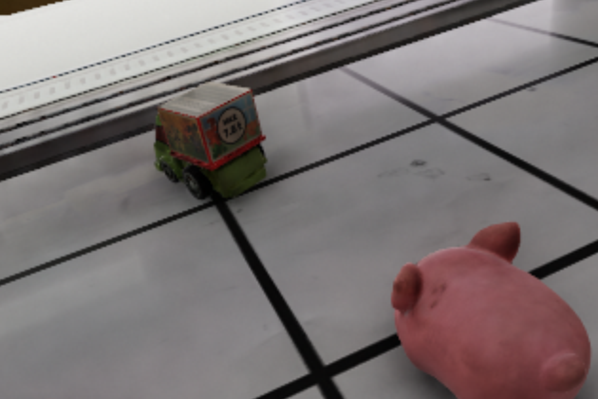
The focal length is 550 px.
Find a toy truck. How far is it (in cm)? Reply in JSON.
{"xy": [217, 120], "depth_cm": 19.7}
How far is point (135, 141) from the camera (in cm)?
28.3
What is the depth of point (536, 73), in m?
0.256
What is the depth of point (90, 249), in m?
0.204
